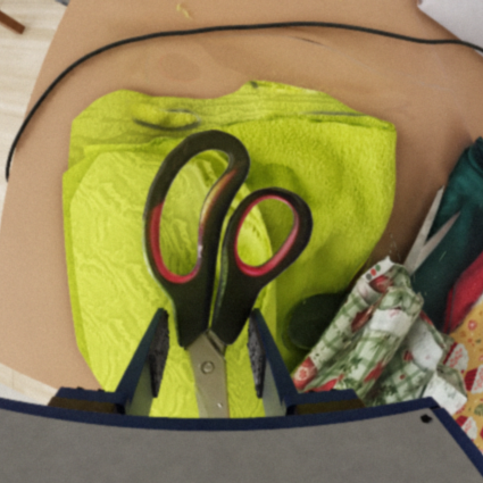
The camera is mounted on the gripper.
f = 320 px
Q1. how much do i slide the jaws over and up or down so they're lined up on the red cloth near 466,291
(Unit: cm) Reply in plain English.
A1. 22.9 cm to the right and 0.5 cm up, roughly.

Q2. Compute the depth of the red cloth near 466,291 in camera coordinates. (Unit: cm) Reply in plain English.
A2. It's 22.6 cm away.

Q3. Say whether the arm needs to shift left or right to align with the black power cord. Reply in plain English.
A3. Easy: left.

Q4. Gripper pointing at the point at 356,359 with under 4 cm of offset from its axis? (Y/N)
A4. N

Q5. What lateral offset do the fingertips have to make up to be aligned with the point at 318,23? (Unit: cm) Reply in plain English.
A5. Best guess: 8.6 cm to the right.

Q6. What's the horizontal offset of the point at 99,342 from the tool tip in this view? (Unit: cm) Reply in plain English.
A6. It comes to 9.0 cm to the left.

